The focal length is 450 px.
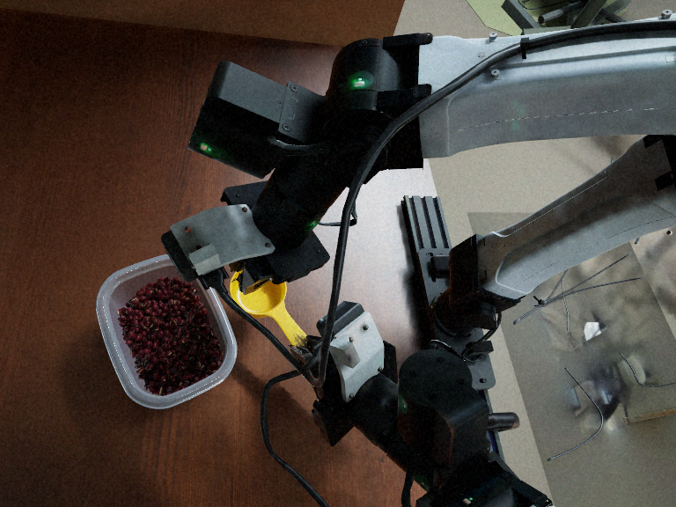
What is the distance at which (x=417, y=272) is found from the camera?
2.146ft

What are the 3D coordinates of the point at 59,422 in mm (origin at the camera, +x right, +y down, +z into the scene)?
(-298, 181, 480)

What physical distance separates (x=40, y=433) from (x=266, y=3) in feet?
2.347

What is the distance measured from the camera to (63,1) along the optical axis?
28.73 inches

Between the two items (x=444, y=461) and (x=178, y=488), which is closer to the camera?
(x=444, y=461)

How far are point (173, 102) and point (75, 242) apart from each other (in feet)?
0.903

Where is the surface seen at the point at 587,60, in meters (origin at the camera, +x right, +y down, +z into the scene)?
(0.138, -0.107, 0.245)

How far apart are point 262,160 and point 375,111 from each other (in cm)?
9.9

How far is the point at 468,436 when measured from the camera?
0.323m

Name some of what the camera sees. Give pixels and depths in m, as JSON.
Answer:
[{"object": "dark red beans", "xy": [165, 387], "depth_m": 0.485}, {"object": "translucent plastic container", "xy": [124, 369], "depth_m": 0.446}]

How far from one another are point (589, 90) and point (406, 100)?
101 millimetres

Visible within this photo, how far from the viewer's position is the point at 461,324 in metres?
0.552

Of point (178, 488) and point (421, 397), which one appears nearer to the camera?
point (421, 397)

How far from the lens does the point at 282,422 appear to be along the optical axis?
0.525 metres

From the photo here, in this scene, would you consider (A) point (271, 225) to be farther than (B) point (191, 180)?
No

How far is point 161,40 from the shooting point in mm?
768

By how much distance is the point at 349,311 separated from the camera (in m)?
0.407

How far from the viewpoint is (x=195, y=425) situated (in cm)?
50.5
